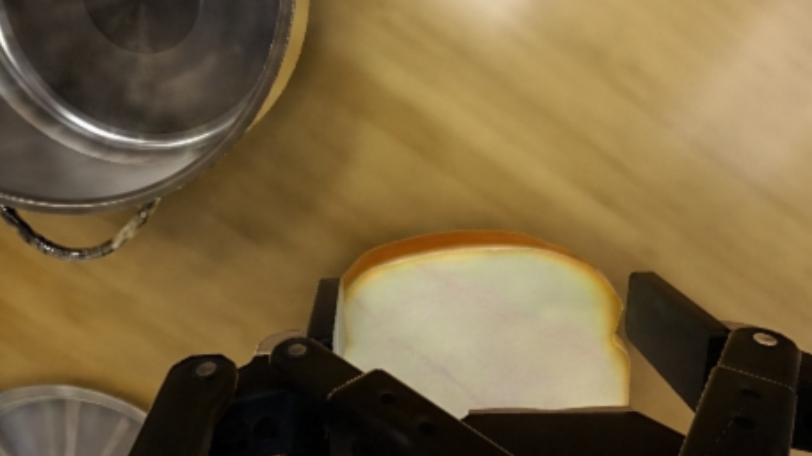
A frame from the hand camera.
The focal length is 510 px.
how far left or right do the fingers have to go to be in line with pixel (6, 269)
(in millimetres) Just the number. Use signs: + is right.
-176
Pixel (6, 269): how far in front of the fingers, along the direction the hand points? (in millimetres) Just the number.
22
